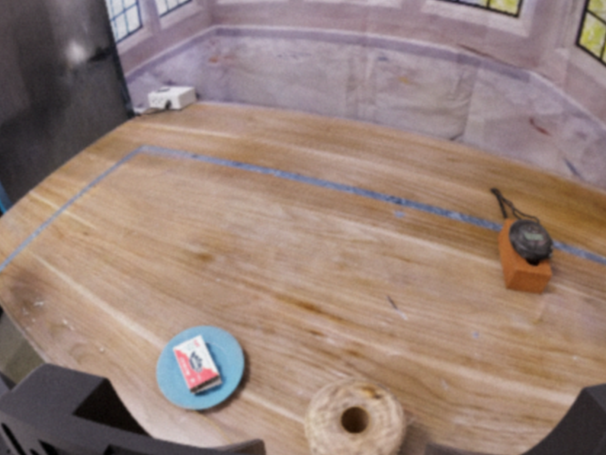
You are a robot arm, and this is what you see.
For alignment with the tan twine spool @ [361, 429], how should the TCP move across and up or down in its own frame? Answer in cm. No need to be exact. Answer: right: 1 centimeter, then down: 8 centimeters
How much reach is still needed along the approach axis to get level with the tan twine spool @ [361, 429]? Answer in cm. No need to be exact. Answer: 9 centimeters
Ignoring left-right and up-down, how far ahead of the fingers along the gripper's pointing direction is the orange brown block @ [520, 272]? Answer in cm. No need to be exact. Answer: 26 centimeters
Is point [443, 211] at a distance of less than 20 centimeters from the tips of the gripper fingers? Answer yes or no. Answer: no
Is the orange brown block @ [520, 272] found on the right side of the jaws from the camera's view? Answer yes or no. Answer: yes
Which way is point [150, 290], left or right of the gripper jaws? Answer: left
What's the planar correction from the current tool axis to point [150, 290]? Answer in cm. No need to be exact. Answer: left: 26 centimeters, then down: 4 centimeters
